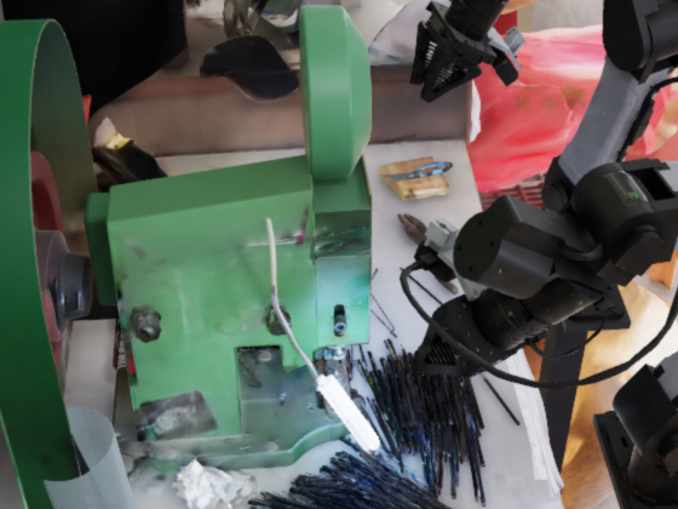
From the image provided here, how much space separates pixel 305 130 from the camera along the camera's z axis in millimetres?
1079

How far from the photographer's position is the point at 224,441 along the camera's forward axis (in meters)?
1.261

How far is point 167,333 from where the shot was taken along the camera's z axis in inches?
45.64

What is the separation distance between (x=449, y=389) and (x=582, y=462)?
2.413 ft

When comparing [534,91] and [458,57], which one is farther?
[534,91]

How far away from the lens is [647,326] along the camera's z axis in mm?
1985

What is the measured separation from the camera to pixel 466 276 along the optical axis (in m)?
0.942

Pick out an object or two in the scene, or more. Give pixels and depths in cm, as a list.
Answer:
- green machine (172, 287): 112.0 cm
- white paper strip (532, 416): 131.8 cm
- crumpled white tissue (212, 485): 123.0 cm

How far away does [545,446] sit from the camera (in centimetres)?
128.5

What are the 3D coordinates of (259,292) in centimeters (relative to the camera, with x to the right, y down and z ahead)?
(-7.6, 3.6, 113.3)

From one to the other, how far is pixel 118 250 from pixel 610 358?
1066mm

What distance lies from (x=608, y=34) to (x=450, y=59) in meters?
0.261

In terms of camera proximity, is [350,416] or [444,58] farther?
[444,58]

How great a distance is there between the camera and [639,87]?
1255 millimetres

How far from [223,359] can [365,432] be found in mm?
171

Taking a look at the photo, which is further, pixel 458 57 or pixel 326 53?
pixel 458 57

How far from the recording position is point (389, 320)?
142.9 cm

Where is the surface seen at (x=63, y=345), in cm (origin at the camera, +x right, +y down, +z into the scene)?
(-31.4, 10.4, 135.7)
